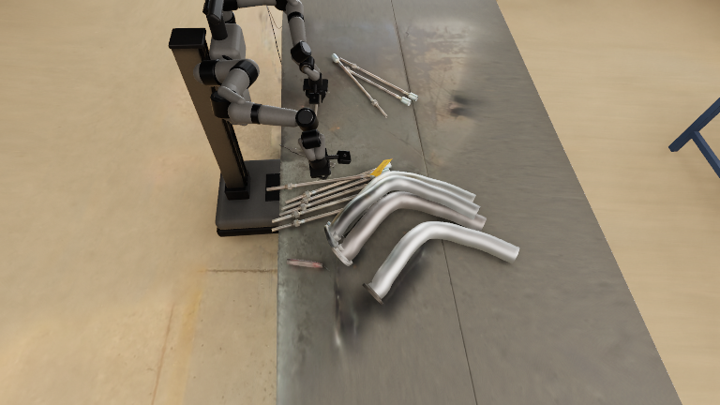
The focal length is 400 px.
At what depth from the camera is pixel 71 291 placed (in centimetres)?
222.7

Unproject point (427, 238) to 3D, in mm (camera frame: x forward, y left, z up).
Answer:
(1373, -229, -123)

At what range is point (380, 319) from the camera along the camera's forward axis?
129.1 cm

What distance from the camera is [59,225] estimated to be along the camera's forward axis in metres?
2.443

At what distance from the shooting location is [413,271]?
4.550ft

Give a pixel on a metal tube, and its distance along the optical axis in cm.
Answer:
(374, 175), 155.1 cm

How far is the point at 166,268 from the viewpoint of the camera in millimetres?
2323

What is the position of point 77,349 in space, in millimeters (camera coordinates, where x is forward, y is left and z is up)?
(2064, 1453, -754)

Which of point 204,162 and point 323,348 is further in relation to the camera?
point 204,162

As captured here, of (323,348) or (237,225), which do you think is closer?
(323,348)

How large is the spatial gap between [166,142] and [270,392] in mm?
1853

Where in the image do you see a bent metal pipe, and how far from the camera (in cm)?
(415, 186), 144.6 cm

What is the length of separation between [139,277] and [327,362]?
62.19 inches

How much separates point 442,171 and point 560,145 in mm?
551

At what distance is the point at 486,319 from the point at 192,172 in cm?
215.2

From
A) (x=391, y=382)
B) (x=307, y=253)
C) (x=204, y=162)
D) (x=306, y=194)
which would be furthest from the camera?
(x=204, y=162)

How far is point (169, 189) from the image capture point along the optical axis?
261.8 centimetres

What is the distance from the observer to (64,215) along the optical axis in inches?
97.76

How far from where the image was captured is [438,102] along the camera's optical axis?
184.9 cm
